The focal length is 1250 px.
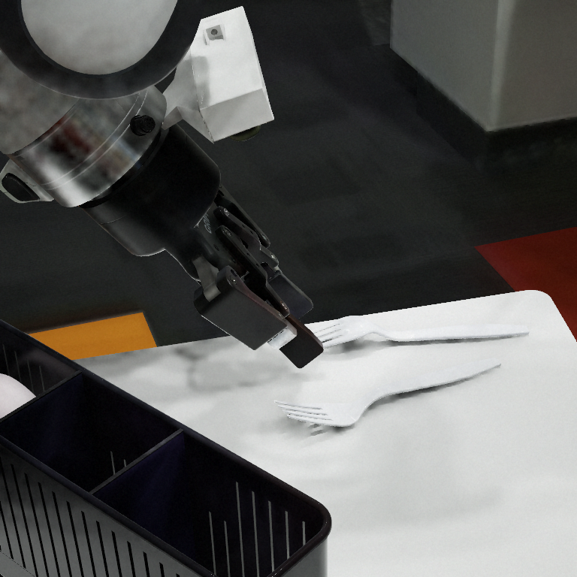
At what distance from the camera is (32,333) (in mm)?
2042

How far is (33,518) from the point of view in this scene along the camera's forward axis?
59.2 centimetres

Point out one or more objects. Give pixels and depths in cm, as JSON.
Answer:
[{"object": "white fork", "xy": [336, 412], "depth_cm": 76.2}]

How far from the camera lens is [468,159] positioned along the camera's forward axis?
8.319 feet

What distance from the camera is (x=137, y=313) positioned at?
208.6 cm

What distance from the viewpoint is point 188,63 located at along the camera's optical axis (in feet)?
2.393

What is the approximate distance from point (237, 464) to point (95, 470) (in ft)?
0.402

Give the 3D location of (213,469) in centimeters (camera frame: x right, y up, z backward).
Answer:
(-3.4, -8.3, -57.3)

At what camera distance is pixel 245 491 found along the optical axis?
0.563 m

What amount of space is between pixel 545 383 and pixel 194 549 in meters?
0.281

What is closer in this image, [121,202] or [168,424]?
[168,424]

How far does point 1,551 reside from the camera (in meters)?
0.639

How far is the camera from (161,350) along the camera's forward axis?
82.7 centimetres

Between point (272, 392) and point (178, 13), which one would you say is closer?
point (178, 13)

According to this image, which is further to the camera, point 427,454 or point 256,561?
point 427,454

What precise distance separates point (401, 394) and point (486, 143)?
1.726 meters

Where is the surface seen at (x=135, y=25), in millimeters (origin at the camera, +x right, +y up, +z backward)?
(-68, 117, -559)

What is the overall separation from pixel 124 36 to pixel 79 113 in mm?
123
